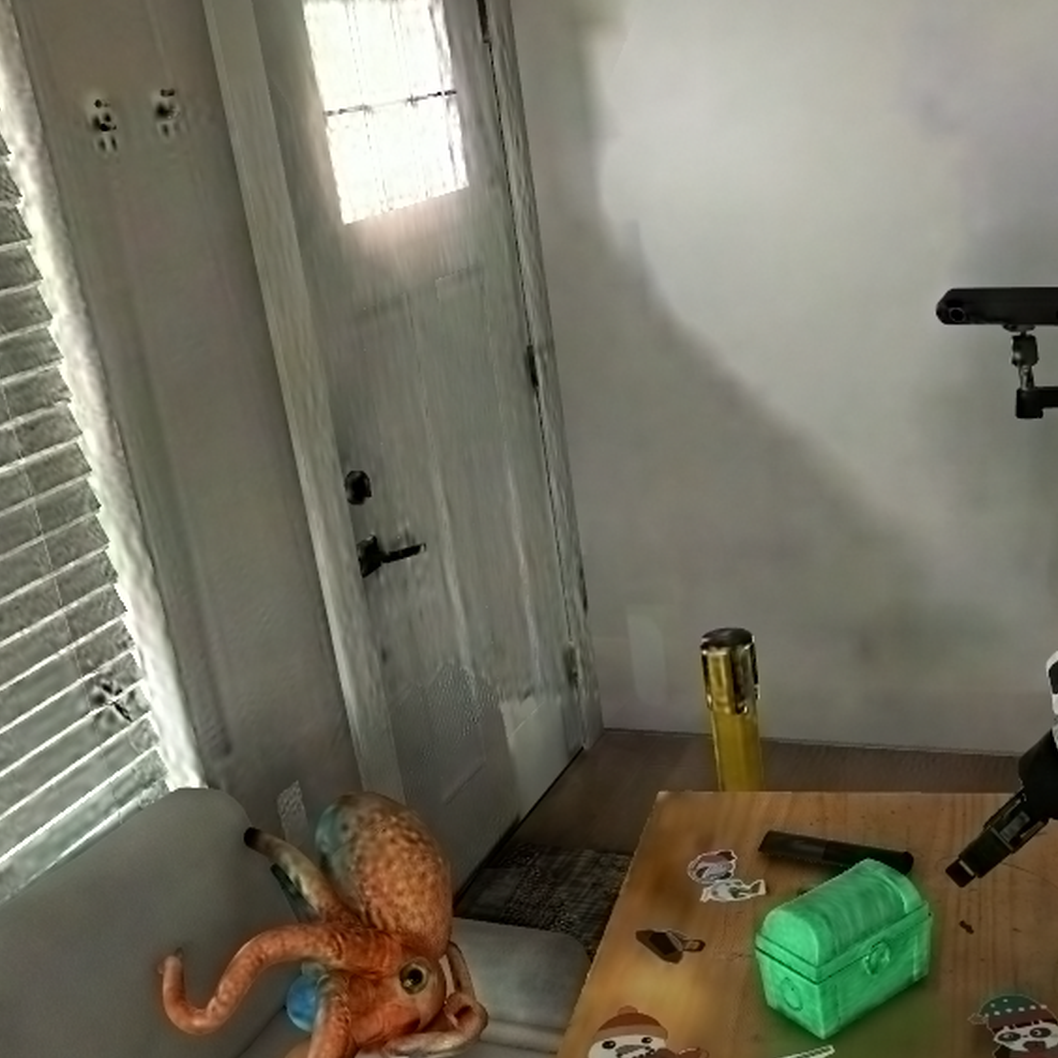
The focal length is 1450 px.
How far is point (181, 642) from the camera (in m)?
2.312
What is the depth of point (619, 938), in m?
1.374
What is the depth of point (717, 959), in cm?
132.6
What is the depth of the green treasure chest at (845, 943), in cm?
123.7
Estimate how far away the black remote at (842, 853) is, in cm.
145.9
